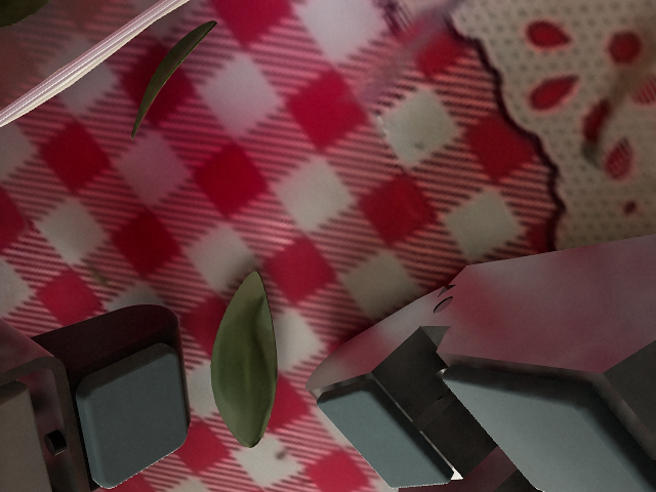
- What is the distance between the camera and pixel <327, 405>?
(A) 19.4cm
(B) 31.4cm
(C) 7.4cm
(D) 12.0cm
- D
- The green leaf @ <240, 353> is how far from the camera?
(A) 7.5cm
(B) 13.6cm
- B
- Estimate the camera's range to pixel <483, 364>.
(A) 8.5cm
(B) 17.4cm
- A
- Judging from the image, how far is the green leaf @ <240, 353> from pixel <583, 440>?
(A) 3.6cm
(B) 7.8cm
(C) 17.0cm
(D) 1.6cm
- B
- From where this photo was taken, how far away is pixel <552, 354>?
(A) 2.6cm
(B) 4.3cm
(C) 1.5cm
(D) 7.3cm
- D
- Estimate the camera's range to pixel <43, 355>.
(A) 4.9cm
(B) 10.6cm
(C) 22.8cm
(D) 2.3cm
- B
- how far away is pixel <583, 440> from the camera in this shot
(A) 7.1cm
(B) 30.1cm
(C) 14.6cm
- A
